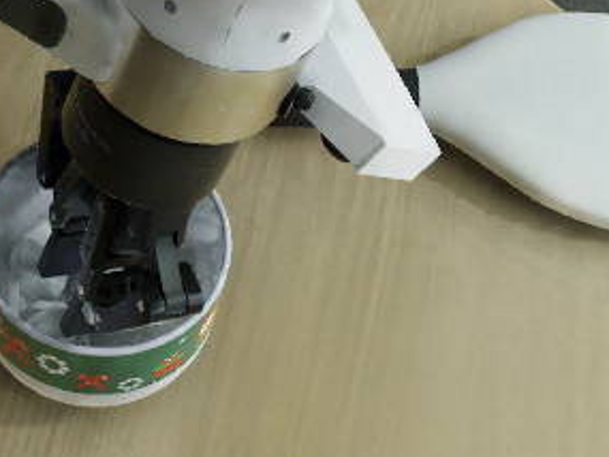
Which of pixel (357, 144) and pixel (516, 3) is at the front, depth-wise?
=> pixel (357, 144)
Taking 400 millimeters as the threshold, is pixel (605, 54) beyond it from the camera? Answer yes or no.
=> yes
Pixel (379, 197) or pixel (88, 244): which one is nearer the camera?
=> pixel (88, 244)
